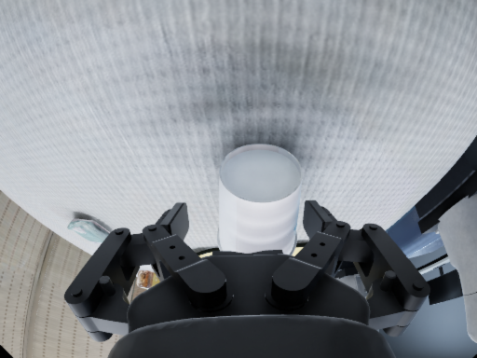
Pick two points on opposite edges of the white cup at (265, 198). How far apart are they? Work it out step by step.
Actual size: about 5.0 cm
Endpoints: (219, 197), (299, 200)
Size in pixels = sqrt((299 - 219)^2 + (200 - 197)^2) = 80 px
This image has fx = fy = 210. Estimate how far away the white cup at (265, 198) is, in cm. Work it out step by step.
Distance = focal length * actual size / size in pixels = 210 * 5.0 / 80 = 13.1 cm
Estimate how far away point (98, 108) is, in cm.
11.7
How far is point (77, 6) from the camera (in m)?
0.060
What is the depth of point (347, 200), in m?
0.208
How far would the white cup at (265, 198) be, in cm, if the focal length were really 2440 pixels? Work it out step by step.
Distance = focal length * actual size / size in pixels = 2440 * 5.0 / 80 = 152.5 cm
